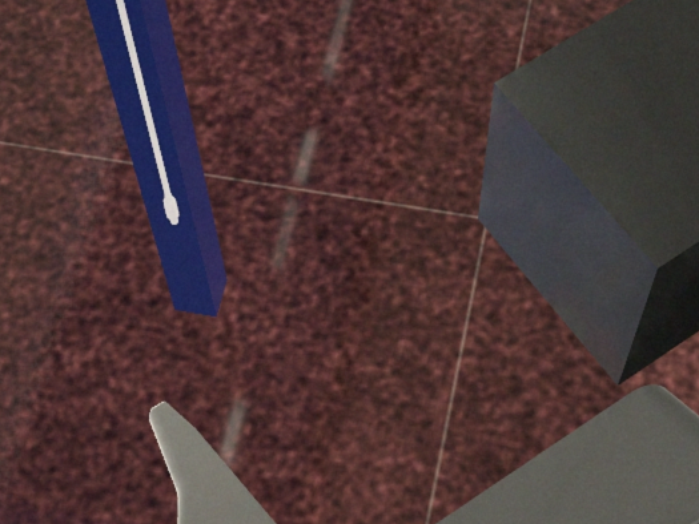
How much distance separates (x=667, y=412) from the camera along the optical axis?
0.663 feet

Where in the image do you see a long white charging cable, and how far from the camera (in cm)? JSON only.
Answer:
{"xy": [171, 202], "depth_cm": 99.2}

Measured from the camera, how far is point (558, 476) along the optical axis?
0.657ft

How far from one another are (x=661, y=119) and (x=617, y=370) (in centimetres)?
2.6

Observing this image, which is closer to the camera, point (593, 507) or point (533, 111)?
point (533, 111)

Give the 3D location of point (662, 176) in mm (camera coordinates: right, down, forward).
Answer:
(26, -7, 135)

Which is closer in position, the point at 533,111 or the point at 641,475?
the point at 533,111

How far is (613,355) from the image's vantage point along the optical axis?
149 millimetres

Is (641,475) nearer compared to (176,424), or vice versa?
(641,475)

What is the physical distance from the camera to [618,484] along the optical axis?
19.7 cm

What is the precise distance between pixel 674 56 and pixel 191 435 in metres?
0.13

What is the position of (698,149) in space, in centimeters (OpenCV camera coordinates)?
(2.9, -0.9, 13.6)

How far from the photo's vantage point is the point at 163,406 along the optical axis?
0.862 feet

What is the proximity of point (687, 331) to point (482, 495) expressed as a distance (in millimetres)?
55

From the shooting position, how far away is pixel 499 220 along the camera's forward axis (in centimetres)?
15.6

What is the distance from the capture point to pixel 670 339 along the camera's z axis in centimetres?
15.1

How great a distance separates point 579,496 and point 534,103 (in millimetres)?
74

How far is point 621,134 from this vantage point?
137 millimetres
